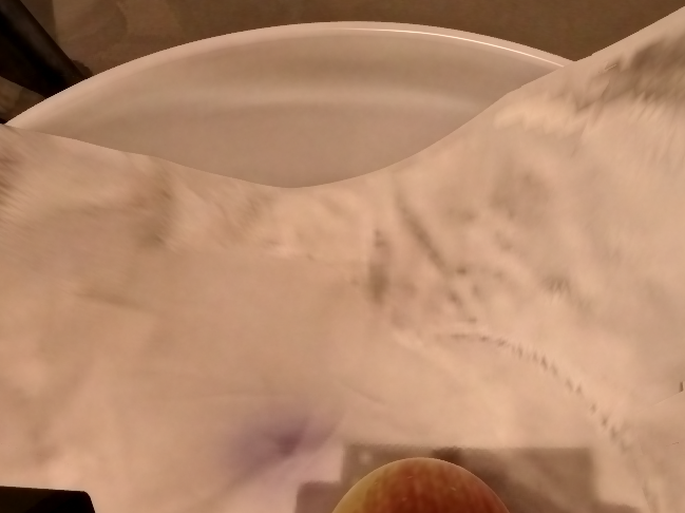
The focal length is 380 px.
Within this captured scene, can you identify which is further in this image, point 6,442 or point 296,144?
point 6,442

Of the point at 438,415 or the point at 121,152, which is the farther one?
the point at 438,415

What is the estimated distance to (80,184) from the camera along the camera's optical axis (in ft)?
0.45

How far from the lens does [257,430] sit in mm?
186

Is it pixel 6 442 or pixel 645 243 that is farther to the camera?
pixel 6 442

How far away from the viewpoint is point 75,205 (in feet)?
0.46

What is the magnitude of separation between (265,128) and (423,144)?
5.0 cm

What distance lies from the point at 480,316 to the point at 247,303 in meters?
0.10

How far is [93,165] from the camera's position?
13.6 centimetres

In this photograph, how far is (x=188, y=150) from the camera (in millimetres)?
137

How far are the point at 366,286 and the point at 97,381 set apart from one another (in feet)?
0.36

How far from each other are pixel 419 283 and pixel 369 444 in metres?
0.10

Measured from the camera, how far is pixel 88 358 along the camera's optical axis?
0.526ft

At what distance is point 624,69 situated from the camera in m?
0.08

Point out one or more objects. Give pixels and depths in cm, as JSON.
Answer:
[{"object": "white bowl", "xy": [281, 84], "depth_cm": 12.2}]

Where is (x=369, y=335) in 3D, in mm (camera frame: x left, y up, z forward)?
(-14, -35, 163)

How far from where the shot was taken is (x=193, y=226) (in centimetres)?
15.0

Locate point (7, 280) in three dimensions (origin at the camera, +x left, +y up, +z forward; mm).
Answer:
(103, -10, 144)
